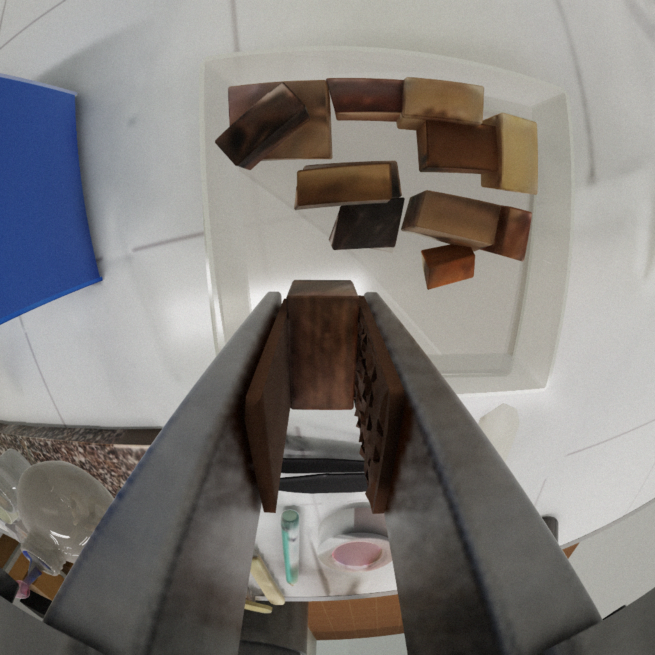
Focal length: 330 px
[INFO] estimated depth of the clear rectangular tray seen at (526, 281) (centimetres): 12
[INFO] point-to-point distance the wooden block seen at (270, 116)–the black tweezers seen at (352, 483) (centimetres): 16
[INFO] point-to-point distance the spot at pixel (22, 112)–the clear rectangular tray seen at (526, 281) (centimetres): 21
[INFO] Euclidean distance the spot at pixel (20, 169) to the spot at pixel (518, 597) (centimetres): 16
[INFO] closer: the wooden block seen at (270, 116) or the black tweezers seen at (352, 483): wooden block
